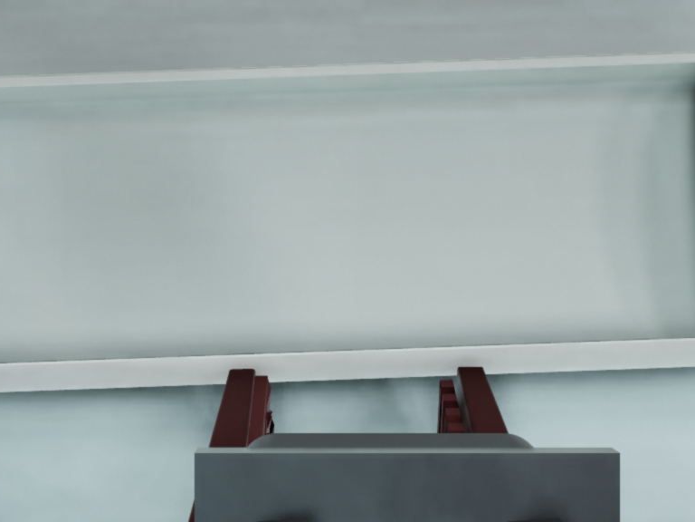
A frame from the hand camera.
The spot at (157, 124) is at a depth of 19.1 cm.
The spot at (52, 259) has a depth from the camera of 18.7 cm.
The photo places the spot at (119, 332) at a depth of 18.5 cm.
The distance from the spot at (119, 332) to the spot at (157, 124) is 3.7 cm.
